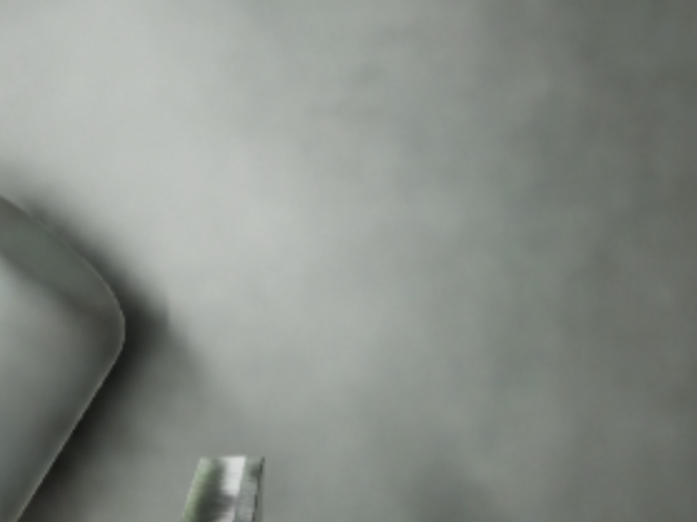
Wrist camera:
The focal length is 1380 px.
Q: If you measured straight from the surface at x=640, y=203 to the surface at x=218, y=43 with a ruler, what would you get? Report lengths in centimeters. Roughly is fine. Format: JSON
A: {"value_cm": 7}
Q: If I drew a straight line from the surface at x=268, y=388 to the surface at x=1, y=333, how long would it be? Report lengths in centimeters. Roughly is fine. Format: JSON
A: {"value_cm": 5}
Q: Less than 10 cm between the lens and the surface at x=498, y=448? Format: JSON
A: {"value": false}
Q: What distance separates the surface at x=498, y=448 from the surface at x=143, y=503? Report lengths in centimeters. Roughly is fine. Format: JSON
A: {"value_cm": 6}
